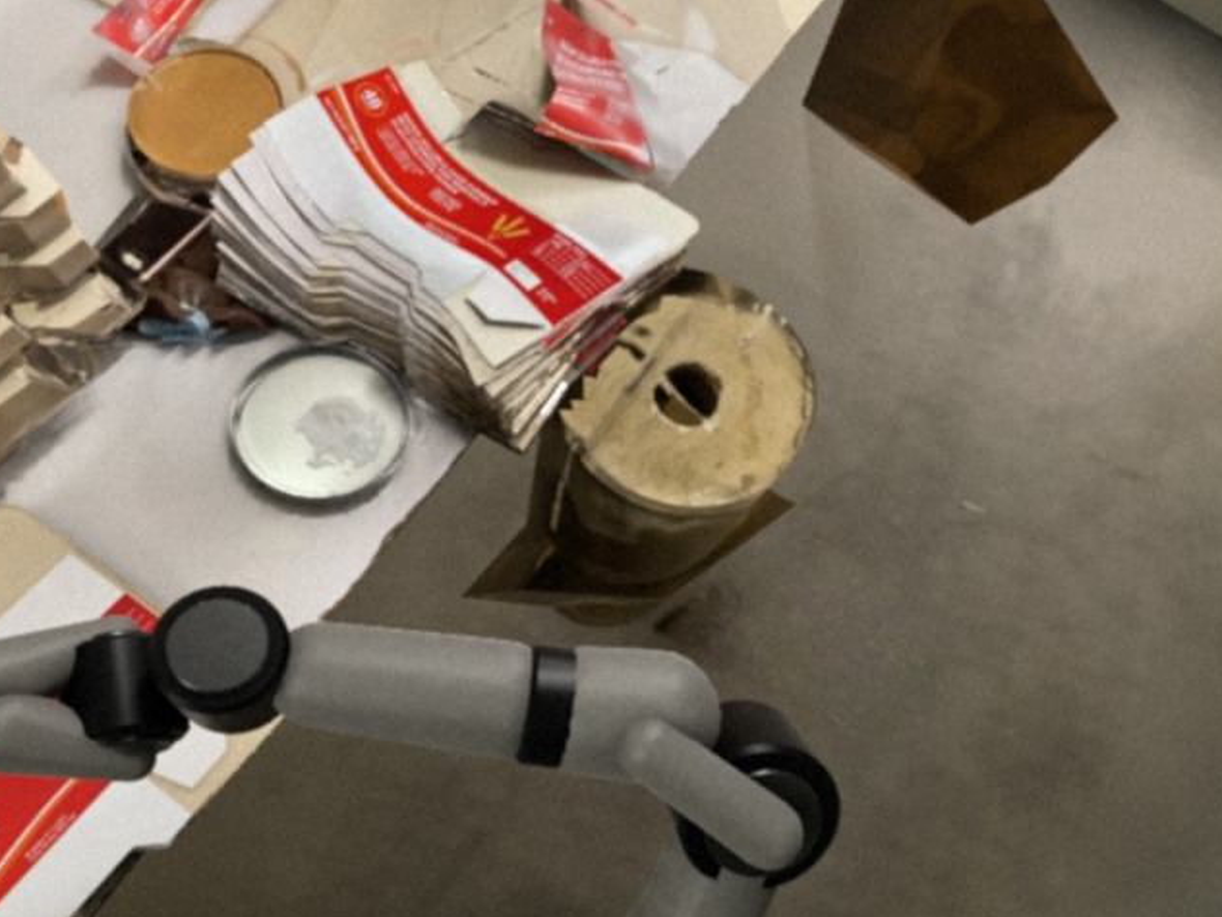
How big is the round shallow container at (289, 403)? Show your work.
True size ≈ 14.8 cm
Edges: (228, 422), (409, 422)
Size in the image = 409 - 228 = 181 px
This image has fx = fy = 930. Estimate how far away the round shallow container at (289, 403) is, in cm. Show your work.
Depth = focal length · true size / size in the image = 930 · 14.8 / 181 = 76.0 cm
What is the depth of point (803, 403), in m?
1.258
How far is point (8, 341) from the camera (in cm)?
65.8
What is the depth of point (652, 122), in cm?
94.3
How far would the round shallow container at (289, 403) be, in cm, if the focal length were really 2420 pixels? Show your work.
Depth = focal length · true size / size in the image = 2420 · 14.8 / 181 = 197.9 cm
